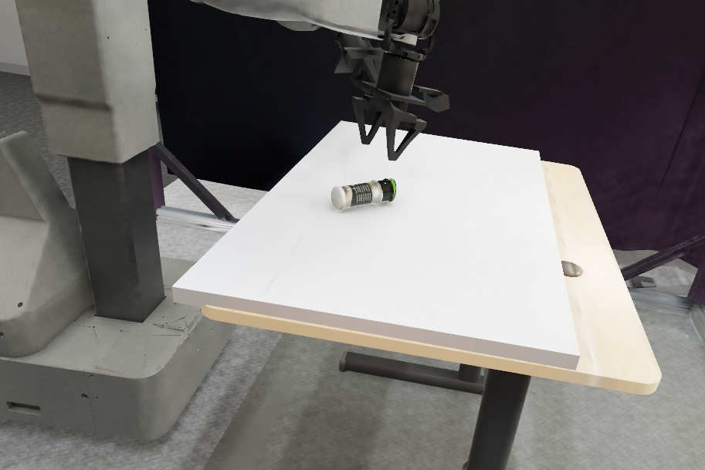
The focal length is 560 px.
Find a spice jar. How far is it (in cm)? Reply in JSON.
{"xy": [356, 194], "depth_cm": 90.7}
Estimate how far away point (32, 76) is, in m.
1.07
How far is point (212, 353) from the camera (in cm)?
152.3
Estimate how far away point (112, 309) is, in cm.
135.5
